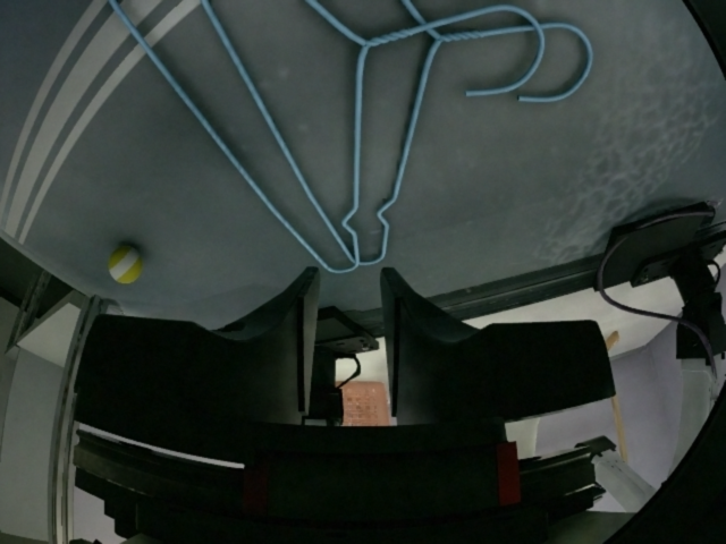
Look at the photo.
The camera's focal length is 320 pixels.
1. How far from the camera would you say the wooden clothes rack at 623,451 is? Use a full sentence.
In this image, the depth of the wooden clothes rack at 623,451 is roughly 54.0 centimeters.
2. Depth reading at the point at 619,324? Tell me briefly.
The depth of the point at 619,324 is 57.7 centimeters.
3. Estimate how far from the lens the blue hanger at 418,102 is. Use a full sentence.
Seen from the camera, the blue hanger at 418,102 lies at a depth of 17.4 centimeters.
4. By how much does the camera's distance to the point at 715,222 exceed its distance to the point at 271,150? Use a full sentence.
Seen from the camera, the point at 715,222 lies further off than the point at 271,150 by about 4.1 centimeters.
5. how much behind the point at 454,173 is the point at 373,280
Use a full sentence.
Compared with the point at 454,173, the point at 373,280 is farther from the lens by 13.0 centimeters.
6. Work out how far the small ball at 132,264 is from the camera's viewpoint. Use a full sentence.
Measured from the camera, the small ball at 132,264 is 27.7 centimeters away.
